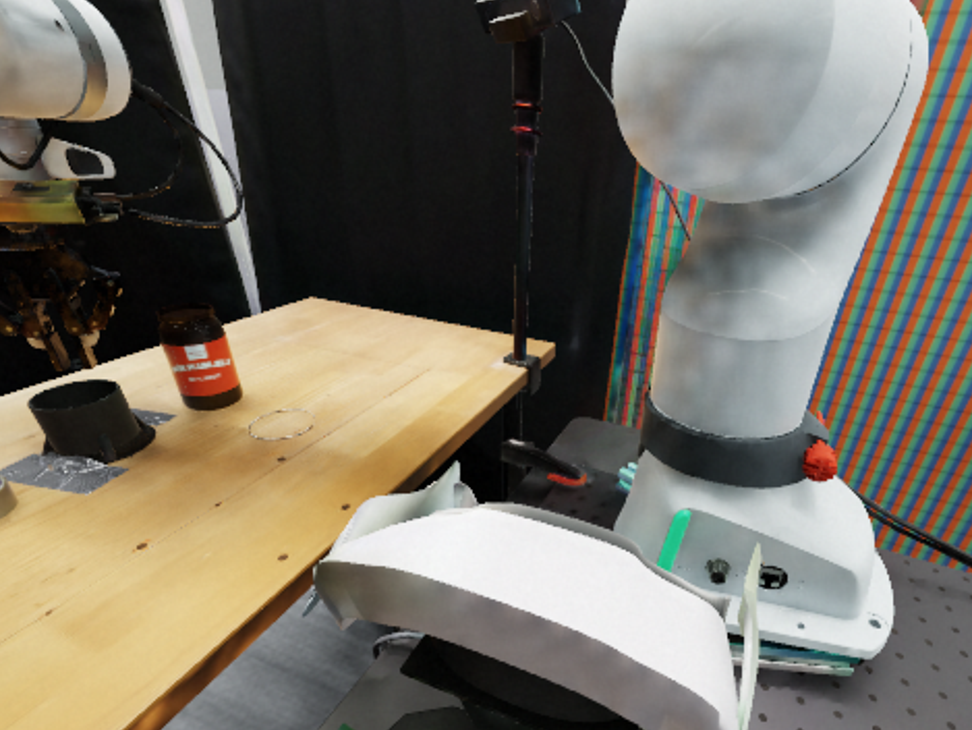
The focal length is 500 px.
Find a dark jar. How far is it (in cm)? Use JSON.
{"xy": [204, 382], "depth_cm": 64.7}
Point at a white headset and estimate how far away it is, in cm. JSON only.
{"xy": [564, 621], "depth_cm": 16.1}
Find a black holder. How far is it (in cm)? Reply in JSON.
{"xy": [75, 455], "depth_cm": 55.4}
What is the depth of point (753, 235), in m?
0.319
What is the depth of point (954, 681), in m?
0.390
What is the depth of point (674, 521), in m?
0.355
